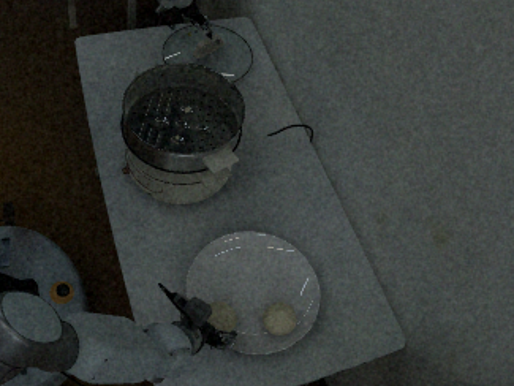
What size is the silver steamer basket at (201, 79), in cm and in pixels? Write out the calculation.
Actual size ~ 30.1 cm
Edge pixels: (123, 114), (243, 120)
Apparent size = sqrt((243 - 123)**2 + (120 - 114)**2) = 120 px
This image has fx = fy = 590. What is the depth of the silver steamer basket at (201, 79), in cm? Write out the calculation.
Depth = focal length * actual size / apparent size = 590 * 30.1 / 120 = 148.0 cm
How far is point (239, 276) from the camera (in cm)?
135.5
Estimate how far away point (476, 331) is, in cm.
109.7
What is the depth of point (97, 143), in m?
1.50
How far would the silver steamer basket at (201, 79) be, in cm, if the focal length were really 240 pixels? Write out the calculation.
Depth = focal length * actual size / apparent size = 240 * 30.1 / 120 = 60.2 cm
